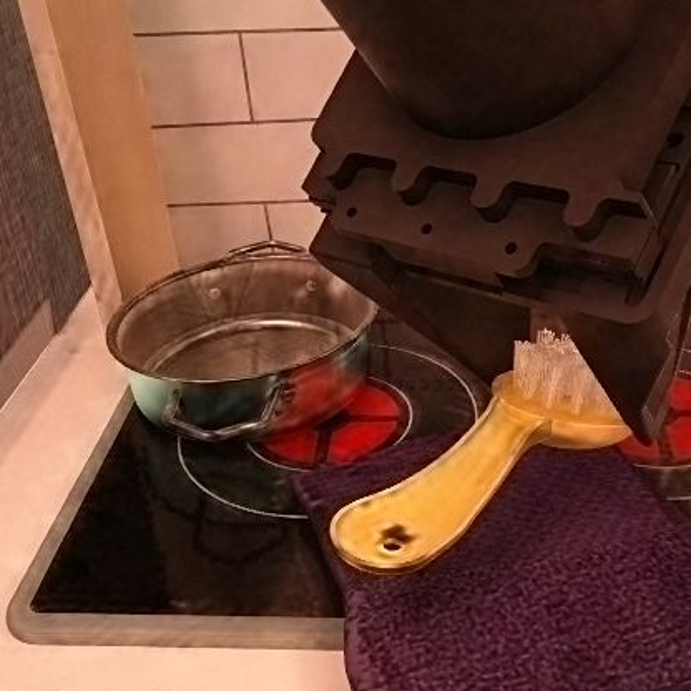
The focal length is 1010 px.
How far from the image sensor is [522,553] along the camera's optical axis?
0.875 feet

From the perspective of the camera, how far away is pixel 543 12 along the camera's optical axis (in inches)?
6.72

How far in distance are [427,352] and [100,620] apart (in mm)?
167

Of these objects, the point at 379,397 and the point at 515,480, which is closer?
the point at 515,480

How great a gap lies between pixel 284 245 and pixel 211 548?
165 mm

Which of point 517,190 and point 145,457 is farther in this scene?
point 145,457

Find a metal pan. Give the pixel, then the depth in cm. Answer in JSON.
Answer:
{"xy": [276, 364], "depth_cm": 39.4}

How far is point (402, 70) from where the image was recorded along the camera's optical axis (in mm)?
185

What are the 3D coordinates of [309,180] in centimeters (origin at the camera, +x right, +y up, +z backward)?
(-0.8, 3.7, -22.5)

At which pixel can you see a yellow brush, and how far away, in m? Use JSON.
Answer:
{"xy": [555, 407], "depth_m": 0.255}

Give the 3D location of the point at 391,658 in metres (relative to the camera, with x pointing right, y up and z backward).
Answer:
(0.011, -0.076, -0.240)

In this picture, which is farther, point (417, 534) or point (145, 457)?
point (145, 457)

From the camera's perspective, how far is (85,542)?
313mm

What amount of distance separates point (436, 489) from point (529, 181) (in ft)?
0.30

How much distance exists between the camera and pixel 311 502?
0.984ft

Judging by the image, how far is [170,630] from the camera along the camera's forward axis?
0.28m

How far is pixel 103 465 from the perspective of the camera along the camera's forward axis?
1.141ft

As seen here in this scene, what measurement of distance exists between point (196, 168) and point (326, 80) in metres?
0.07

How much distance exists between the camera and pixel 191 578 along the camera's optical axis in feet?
0.96
